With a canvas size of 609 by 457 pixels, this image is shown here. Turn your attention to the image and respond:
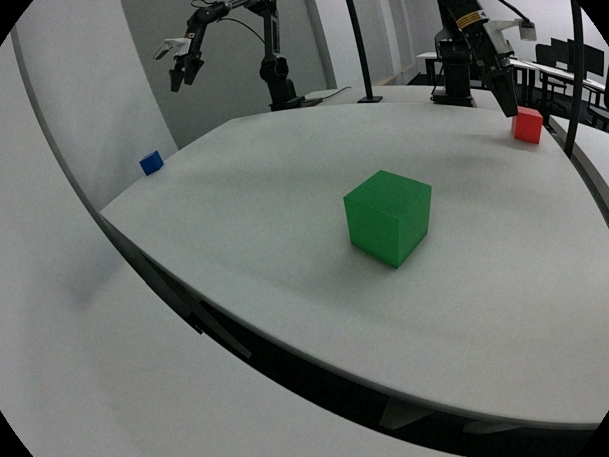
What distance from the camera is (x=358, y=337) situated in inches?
5.76

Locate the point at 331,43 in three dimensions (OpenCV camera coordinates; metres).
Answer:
(0.223, -1.535, 1.611)

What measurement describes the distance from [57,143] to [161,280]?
683 millimetres

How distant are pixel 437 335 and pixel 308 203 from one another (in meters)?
0.20

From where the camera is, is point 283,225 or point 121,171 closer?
point 283,225

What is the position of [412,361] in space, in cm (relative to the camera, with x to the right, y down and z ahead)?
(6.5, 8.0, 12.3)

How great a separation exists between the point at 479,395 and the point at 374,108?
582 millimetres

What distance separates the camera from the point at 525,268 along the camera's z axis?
0.14 m

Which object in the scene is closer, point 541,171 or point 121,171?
point 541,171

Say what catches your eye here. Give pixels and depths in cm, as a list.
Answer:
- red cube (522,126): 26.5 cm
- green cube (380,213): 15.8 cm
- blue cube (148,162): 59.0 cm

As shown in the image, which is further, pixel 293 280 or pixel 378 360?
pixel 293 280

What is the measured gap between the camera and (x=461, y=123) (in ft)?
1.20

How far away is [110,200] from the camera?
0.67 m

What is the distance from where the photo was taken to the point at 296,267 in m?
0.21

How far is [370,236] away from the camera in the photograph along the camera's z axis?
18.2 centimetres

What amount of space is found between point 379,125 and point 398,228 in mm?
346

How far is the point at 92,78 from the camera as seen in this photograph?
1.605 ft

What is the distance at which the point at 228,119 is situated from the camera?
1.13 meters
